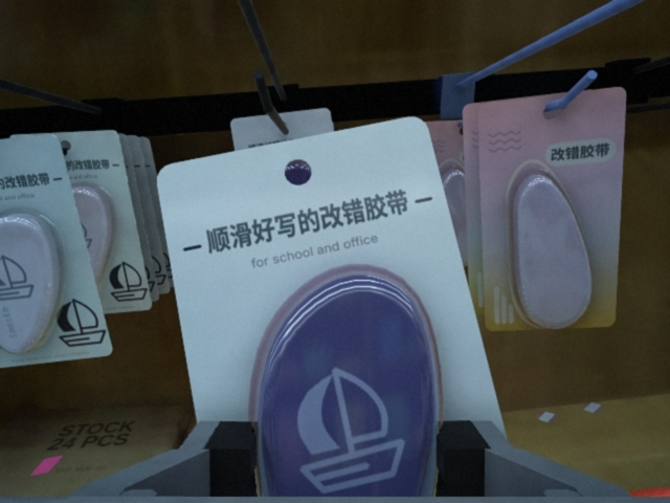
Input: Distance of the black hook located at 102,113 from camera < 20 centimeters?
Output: nope
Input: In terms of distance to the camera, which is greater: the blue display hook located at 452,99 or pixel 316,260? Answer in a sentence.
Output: Between the blue display hook located at 452,99 and pixel 316,260, the one lying at greater depth is the blue display hook located at 452,99.
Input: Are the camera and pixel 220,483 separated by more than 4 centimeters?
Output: yep
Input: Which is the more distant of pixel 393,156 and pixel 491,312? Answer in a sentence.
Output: In this photo, of pixel 393,156 and pixel 491,312, the more distant one is pixel 491,312.
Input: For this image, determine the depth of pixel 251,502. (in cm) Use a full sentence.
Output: The distance between the camera and pixel 251,502 comes out to 6.0 centimeters.
